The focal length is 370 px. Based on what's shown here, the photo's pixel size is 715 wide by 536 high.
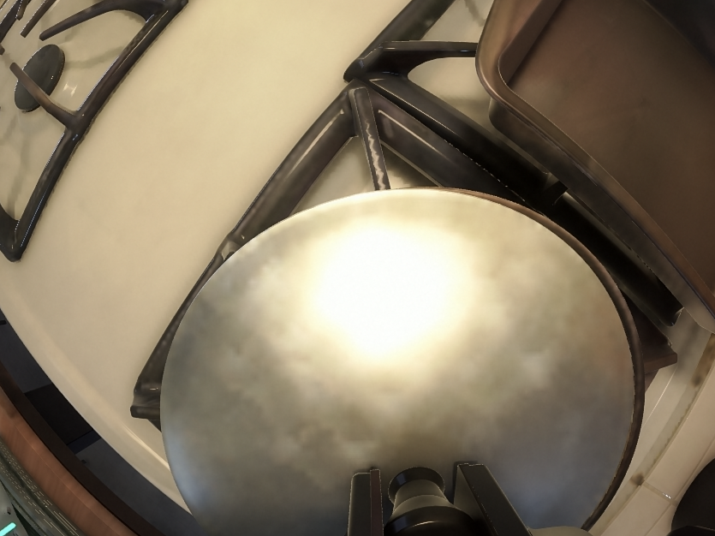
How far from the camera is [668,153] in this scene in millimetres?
150

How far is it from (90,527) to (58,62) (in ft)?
1.595

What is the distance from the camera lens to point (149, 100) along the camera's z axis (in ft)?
0.626

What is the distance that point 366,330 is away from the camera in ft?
0.279

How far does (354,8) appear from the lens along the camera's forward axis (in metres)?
0.188

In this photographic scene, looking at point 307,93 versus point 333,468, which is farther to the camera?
point 307,93

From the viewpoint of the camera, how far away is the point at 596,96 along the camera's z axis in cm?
15.2

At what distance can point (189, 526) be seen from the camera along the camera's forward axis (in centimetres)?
114.1

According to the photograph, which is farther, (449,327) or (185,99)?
(185,99)

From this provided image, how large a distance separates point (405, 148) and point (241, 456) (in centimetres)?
15.8

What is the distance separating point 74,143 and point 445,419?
10.57 inches

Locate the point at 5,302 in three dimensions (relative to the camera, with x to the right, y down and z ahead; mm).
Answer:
(-273, 31, 189)

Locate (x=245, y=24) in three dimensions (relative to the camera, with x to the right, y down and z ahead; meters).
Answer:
(-0.073, -0.154, 0.190)

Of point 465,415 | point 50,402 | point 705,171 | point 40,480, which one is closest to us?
point 465,415

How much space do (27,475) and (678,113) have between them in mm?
714

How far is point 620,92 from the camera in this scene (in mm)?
152

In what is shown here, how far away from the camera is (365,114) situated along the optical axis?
0.155 metres
